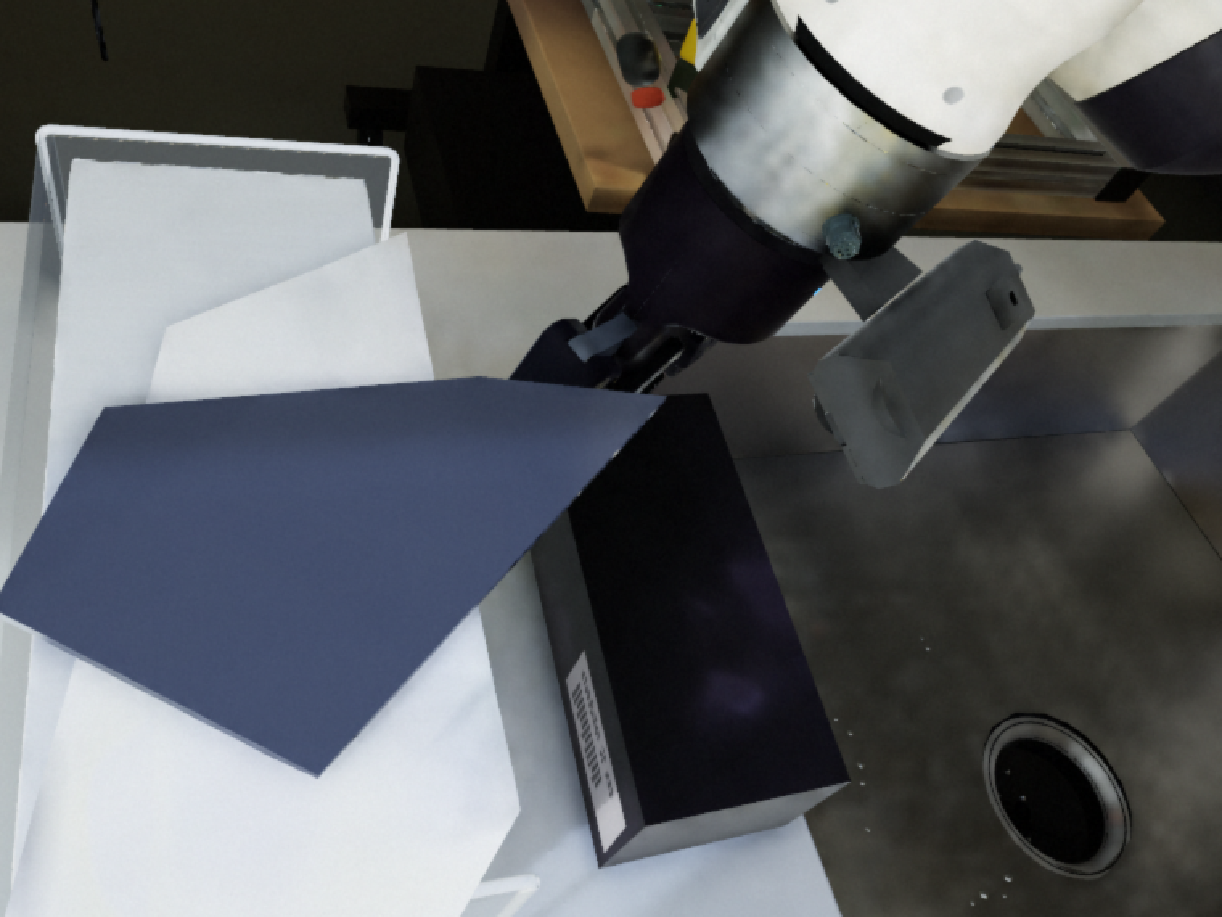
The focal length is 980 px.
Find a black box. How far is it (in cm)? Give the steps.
Location: (656, 607)
Edges: (551, 651), (782, 596)
Size in the image = √((782 − 551)² + (651 − 596)²) = 237 px
Physical size ≈ 10.2 cm
Depth = focal length × physical size / size in the image = 980 × 10.2 / 237 = 42.2 cm
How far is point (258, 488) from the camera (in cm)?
24.7
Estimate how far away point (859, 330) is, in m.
0.308
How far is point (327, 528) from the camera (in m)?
0.245
